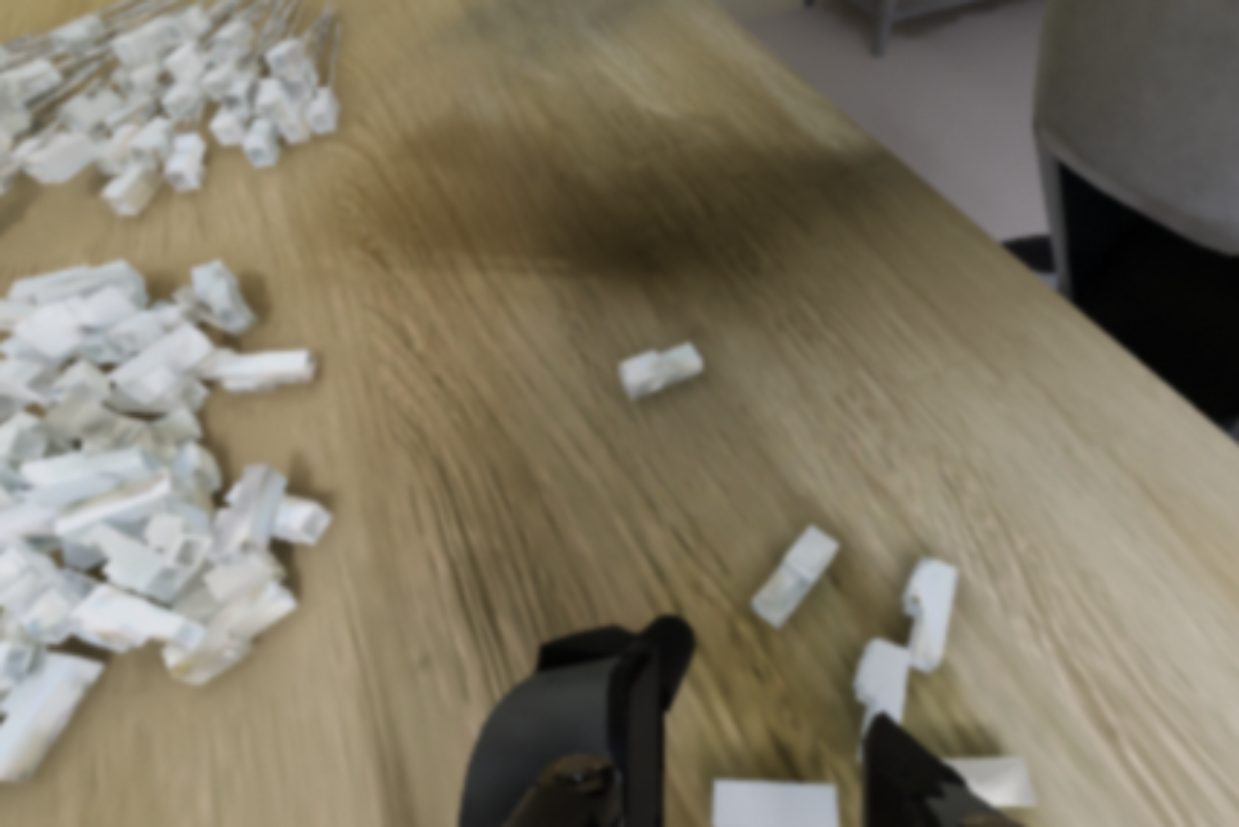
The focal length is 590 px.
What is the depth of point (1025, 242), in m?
0.820
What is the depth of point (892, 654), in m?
0.139
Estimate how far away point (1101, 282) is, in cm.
57.6
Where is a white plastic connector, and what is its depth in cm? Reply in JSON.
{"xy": [732, 799], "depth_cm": 12.4}
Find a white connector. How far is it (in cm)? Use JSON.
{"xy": [79, 323], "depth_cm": 17.9}
